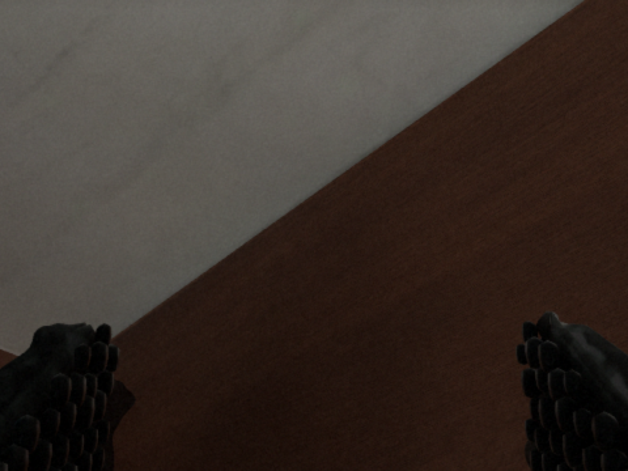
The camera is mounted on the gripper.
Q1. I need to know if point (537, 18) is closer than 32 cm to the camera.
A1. no

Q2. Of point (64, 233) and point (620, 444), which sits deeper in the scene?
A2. point (64, 233)

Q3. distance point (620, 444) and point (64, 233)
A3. 64.4 cm

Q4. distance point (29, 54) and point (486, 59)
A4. 31.7 cm

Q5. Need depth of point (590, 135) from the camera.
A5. 44.6 cm

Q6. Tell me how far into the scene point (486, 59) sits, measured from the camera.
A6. 53.8 cm

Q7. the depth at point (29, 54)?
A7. 52.2 cm

